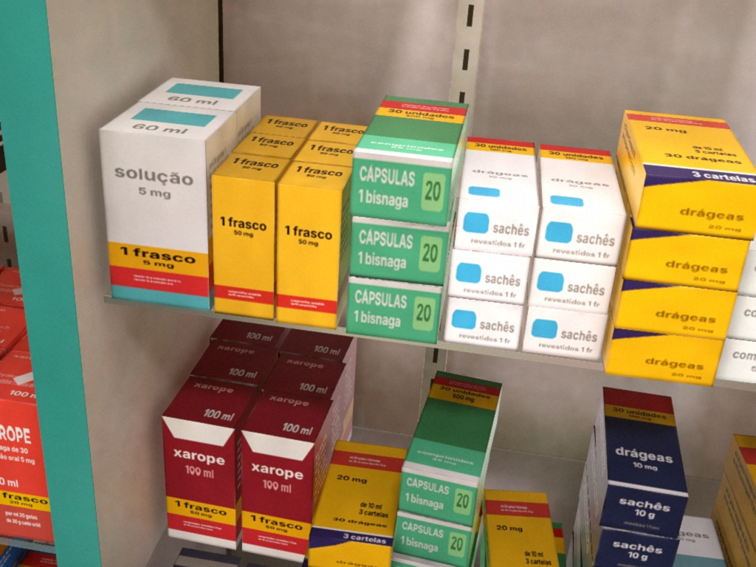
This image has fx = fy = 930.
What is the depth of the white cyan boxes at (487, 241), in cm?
50.0
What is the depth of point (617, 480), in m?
0.57
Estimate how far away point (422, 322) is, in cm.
53.1
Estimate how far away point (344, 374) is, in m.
0.76
